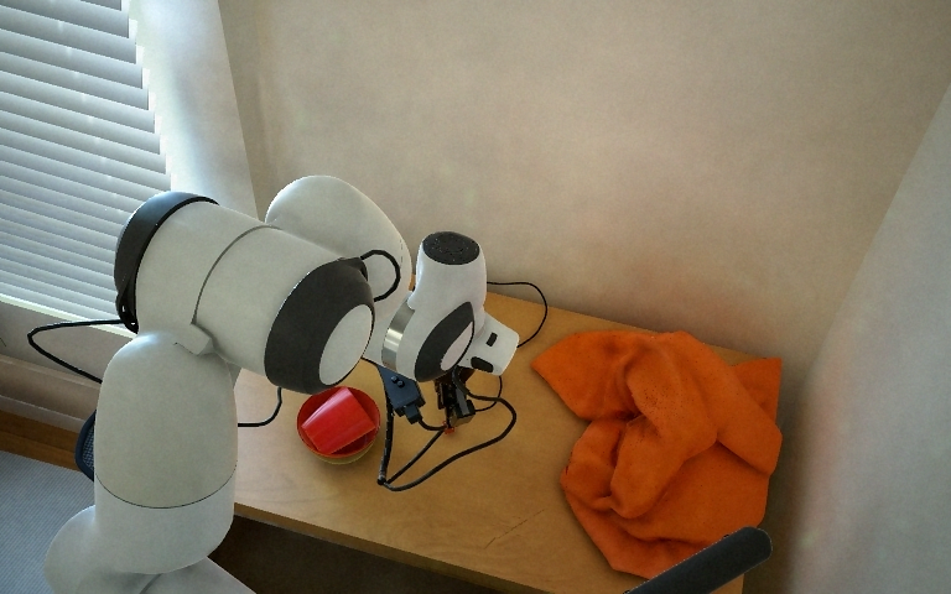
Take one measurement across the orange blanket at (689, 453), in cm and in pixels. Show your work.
True size ≈ 29.4 cm
Opposite edges: (571, 455), (778, 452)
Size in the image = √((778 − 571)² + (455 − 452)²) = 207 px
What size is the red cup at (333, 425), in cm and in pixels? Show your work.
True size ≈ 8.4 cm
Opposite edges: (312, 442), (360, 405)
Size in the image = √((360 − 312)² + (442 − 405)²) = 61 px
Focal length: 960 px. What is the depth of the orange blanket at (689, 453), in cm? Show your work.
Distance from the camera = focal length × true size / size in the image = 960 × 29.4 / 207 = 136.3 cm
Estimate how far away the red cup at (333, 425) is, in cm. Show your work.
Distance from the camera = focal length × true size / size in the image = 960 × 8.4 / 61 = 132.2 cm
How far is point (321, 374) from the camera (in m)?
0.715
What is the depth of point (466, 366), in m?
1.231
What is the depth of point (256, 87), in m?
1.439
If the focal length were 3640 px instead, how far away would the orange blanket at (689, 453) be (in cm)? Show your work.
Distance from the camera = focal length × true size / size in the image = 3640 × 29.4 / 207 = 517.0 cm
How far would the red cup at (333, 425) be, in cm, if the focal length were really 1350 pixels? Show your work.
Distance from the camera = focal length × true size / size in the image = 1350 × 8.4 / 61 = 185.9 cm
